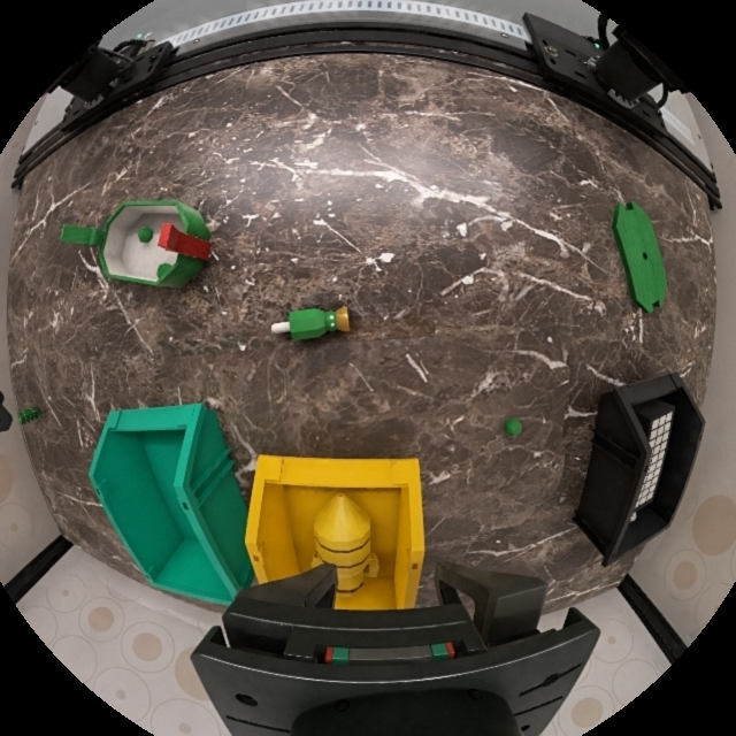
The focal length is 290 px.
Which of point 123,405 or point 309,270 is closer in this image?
point 309,270

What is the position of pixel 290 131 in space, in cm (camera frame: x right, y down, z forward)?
(-6.4, -19.5, 18.1)

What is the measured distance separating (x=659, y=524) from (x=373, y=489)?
1.127 feet

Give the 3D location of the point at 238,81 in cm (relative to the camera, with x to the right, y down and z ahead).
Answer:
(-12.5, -27.7, 16.5)

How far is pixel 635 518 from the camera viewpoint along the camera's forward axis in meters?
0.201

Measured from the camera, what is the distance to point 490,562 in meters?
0.261

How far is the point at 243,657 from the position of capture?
3.8 centimetres

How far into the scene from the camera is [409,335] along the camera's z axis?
0.214 metres

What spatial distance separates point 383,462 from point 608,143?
0.399 meters

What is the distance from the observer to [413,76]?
0.167 metres

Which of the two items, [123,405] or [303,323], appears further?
[123,405]

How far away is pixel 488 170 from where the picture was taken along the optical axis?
0.187 m

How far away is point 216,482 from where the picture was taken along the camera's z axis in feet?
0.647

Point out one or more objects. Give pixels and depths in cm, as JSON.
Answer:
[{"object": "black storage bin", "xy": [606, 484], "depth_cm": 20.4}, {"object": "green box", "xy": [188, 242], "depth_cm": 16.5}, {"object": "yellow container", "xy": [347, 533], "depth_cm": 19.8}, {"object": "green storage bin", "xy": [192, 510], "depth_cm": 15.7}, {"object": "board", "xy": [638, 276], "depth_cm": 19.1}]

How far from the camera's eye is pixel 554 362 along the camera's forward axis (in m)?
0.217

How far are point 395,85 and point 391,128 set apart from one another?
0.177 feet

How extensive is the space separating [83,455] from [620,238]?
0.661m
